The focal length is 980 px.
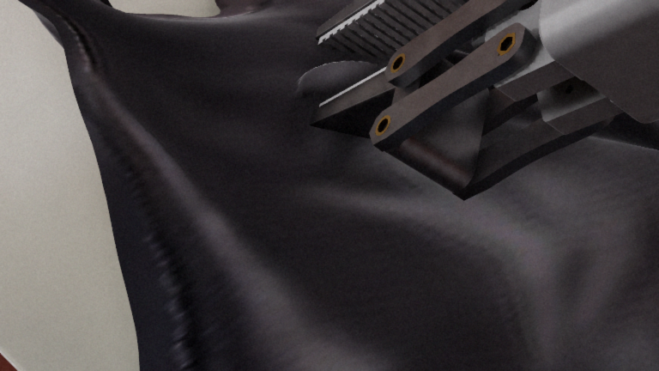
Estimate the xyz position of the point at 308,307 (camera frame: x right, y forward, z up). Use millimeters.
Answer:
(-6, 273, -34)

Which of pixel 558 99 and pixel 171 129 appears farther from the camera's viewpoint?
pixel 171 129

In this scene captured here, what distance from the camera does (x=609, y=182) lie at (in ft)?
0.95

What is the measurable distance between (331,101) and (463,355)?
0.09 metres

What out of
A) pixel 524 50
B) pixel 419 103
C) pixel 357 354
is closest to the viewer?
pixel 524 50

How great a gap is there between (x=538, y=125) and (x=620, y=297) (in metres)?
0.07

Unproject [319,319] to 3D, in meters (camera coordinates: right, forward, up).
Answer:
(-0.003, 0.272, -0.037)

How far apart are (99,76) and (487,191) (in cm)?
12.1

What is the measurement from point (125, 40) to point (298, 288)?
101 millimetres

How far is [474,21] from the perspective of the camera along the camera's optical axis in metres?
0.24

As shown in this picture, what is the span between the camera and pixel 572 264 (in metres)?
0.28

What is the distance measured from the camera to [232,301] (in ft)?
0.90

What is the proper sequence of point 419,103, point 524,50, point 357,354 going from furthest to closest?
point 357,354 > point 419,103 > point 524,50

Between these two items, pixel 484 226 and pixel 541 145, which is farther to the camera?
pixel 484 226

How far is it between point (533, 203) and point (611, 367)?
0.05m

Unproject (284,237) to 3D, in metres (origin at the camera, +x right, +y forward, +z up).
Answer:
(-0.013, 0.281, -0.015)

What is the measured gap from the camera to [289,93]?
309 millimetres

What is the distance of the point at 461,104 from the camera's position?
265 mm

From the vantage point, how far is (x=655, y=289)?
286 millimetres

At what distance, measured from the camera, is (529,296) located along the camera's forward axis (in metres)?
0.28

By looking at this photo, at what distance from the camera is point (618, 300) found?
0.28 metres

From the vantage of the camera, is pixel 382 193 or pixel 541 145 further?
pixel 382 193

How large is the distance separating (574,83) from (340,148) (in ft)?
0.29
